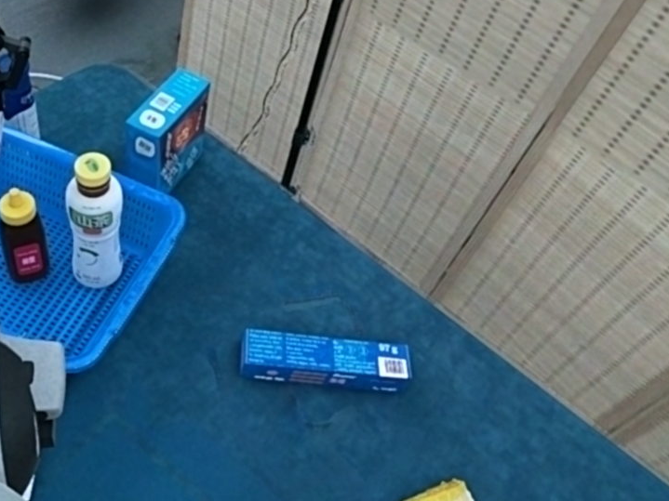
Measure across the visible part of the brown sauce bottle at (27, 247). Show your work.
Real size ≈ 5.6 cm
Edge pixels: (2, 252), (48, 244)
Size in the image = √((48 − 2)² + (252 − 244)²) = 47 px
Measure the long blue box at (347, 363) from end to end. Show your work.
Real size ≈ 21.8 cm
Edge pixels: (241, 352), (410, 370)
Size in the image = √((410 − 241)² + (370 − 352)²) = 170 px
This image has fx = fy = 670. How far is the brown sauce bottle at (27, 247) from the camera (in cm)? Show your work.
Depth = focal length × real size / size in the image = 670 × 5.6 / 47 = 79.8 cm
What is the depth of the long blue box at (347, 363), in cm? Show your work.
Depth = focal length × real size / size in the image = 670 × 21.8 / 170 = 85.9 cm
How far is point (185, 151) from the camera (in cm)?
101.8
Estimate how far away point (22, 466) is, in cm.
43.8
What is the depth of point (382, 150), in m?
1.615
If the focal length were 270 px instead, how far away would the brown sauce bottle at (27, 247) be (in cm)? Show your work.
Depth = focal length × real size / size in the image = 270 × 5.6 / 47 = 32.2 cm
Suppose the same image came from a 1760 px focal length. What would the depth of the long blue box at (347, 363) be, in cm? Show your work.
Depth = focal length × real size / size in the image = 1760 × 21.8 / 170 = 225.7 cm
